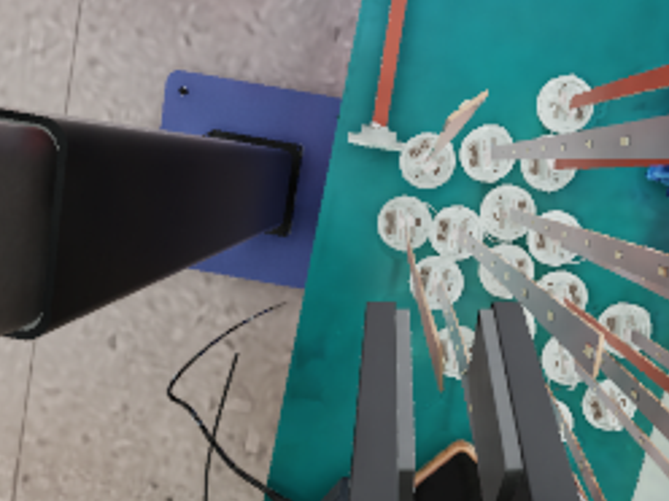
What's the 3D distance pixel (28, 49) to pixel (125, 259)? -> My estimate is 93.5 cm.
Estimate how far from the lens pixel (171, 292) is. -> I'd estimate 123.3 cm.
Find the distance between pixel (28, 49) and the camera. -> The depth is 119.1 cm.
pixel (125, 259) or pixel (130, 60) nearer to camera -> It looks like pixel (125, 259) is nearer.
How much distance separates the camera from pixel (155, 259)? -> Around 56.6 cm.
